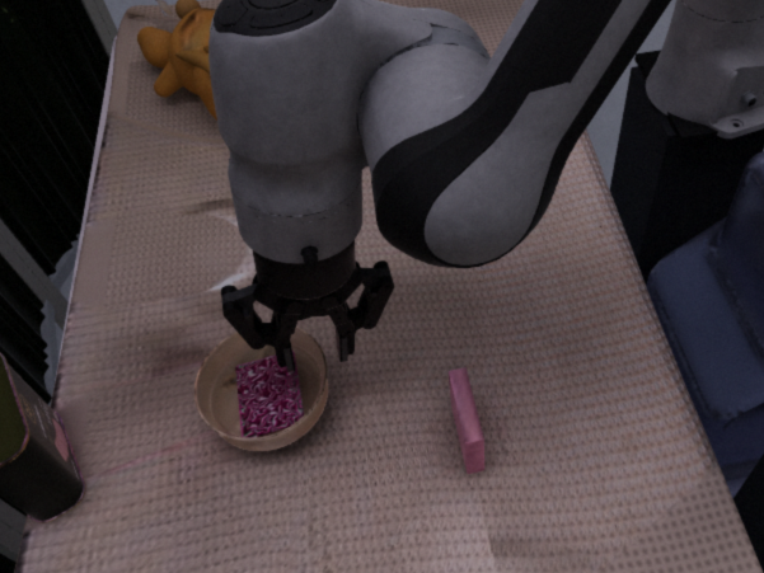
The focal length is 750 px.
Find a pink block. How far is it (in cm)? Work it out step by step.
Location: (472, 442)
Edge pixels: (455, 369), (478, 471)
Apparent size = √((478 − 455)² + (471 − 369)²) = 105 px
Actual size ≈ 9.2 cm
Depth = focal length × actual size ÷ apparent size = 750 × 9.2 ÷ 105 = 65.7 cm
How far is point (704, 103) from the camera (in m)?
0.909
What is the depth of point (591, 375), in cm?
72.4
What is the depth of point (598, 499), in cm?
64.8
